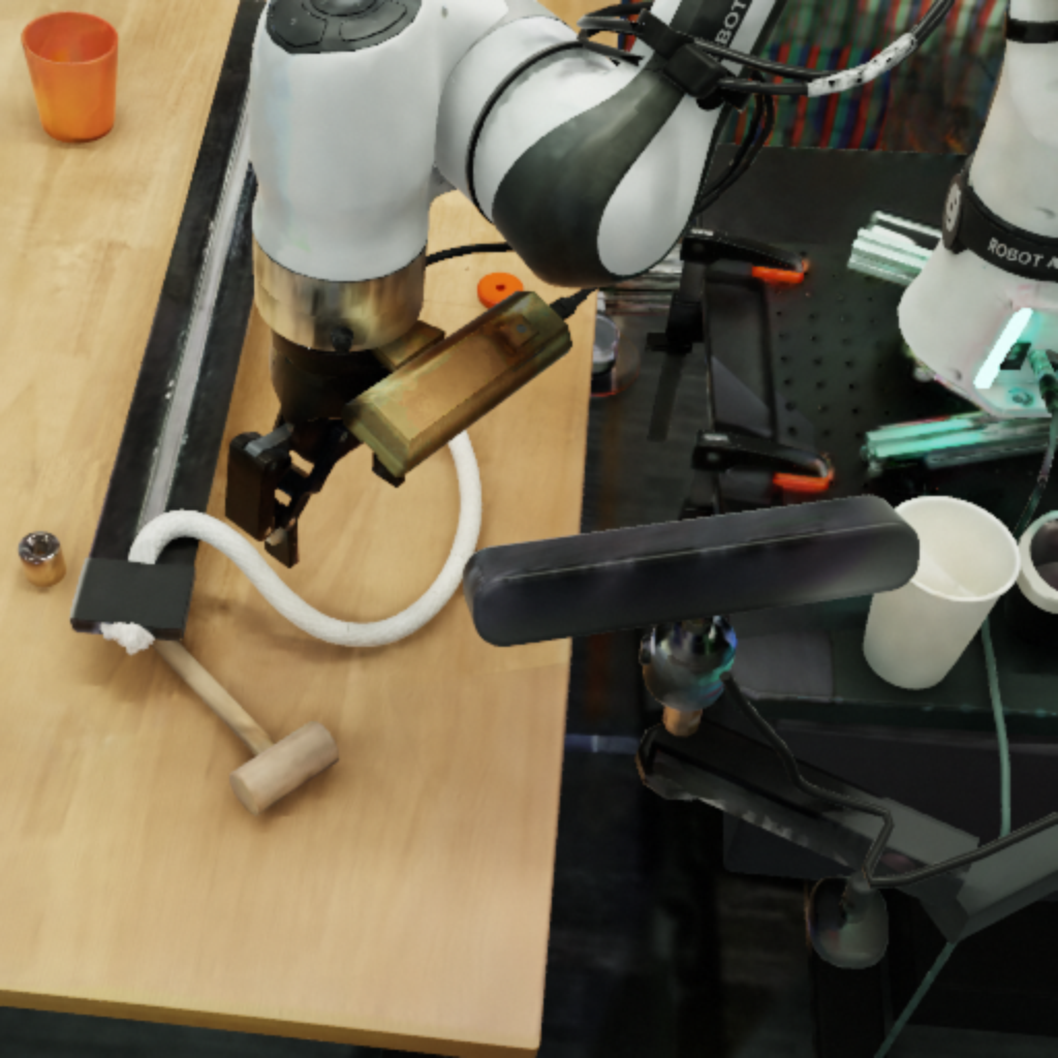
longest side of the wrench socket ... 0.038 m
the orange cup at <77, 91> len ... 0.106 m
the orange cup at <77, 91> grasp width ... 0.070 m
the wrench socket real width ... 0.026 m
far object the orange cup at <77, 91> vs the cup at <904, 627> ... the orange cup
